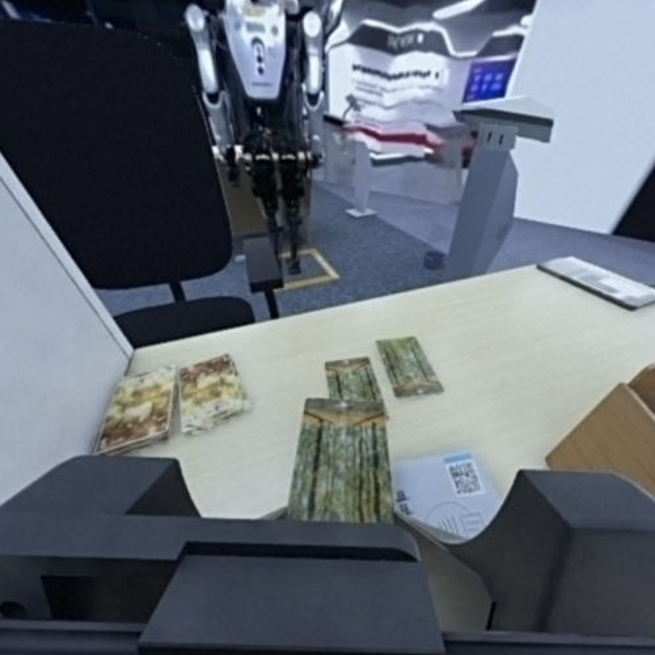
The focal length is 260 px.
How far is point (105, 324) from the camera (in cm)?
27.4
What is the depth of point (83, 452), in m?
0.211
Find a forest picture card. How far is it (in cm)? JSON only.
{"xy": [413, 367], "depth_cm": 29.5}
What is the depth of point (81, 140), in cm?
60.4
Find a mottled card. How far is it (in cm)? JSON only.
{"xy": [147, 402], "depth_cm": 24.9}
